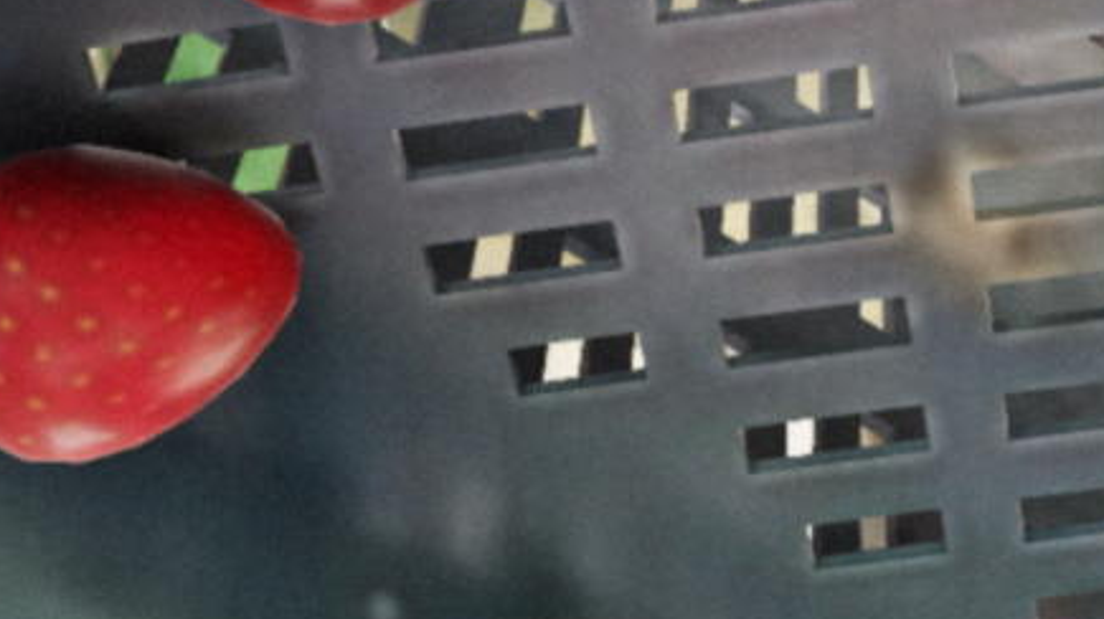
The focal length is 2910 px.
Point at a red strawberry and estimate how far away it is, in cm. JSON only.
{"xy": [161, 287], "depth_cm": 28.4}
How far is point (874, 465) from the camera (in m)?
0.326
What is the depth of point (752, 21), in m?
0.300
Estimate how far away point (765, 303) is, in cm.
31.6
